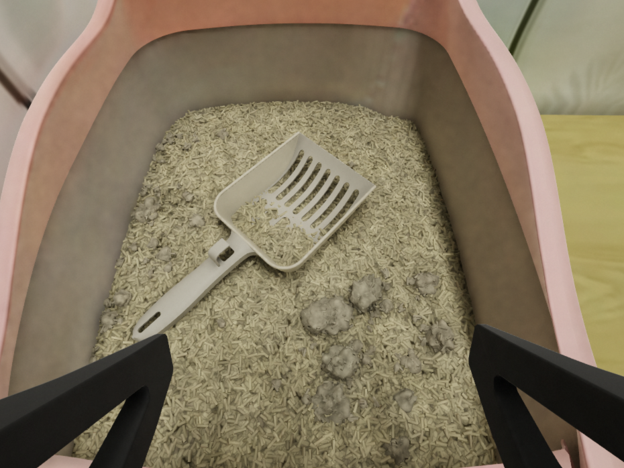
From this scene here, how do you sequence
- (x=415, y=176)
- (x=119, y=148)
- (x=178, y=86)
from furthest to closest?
1. (x=178, y=86)
2. (x=415, y=176)
3. (x=119, y=148)

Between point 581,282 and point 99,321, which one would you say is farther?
point 581,282

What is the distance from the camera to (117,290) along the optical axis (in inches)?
11.51

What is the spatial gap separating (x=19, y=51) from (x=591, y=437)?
0.339 metres

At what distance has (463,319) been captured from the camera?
0.274 meters

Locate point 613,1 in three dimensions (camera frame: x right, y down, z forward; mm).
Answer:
(291, -224, 346)

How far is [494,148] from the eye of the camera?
0.813 feet

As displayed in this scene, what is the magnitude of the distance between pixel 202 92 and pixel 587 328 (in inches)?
17.10

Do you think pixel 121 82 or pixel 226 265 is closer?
pixel 226 265

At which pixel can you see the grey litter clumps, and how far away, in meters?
(315, 318), 0.262 meters

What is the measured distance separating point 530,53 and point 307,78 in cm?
24.5

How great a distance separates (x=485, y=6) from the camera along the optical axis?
352mm

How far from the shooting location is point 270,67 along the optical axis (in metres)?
0.382

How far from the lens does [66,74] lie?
0.223 m

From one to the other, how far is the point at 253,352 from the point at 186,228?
130mm

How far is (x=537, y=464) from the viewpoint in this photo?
0.078 metres

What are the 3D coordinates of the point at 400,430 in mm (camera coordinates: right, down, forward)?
(59, 132, 235)

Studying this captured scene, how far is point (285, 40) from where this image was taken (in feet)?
1.174

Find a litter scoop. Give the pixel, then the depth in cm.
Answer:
(203, 275), 28.0 cm
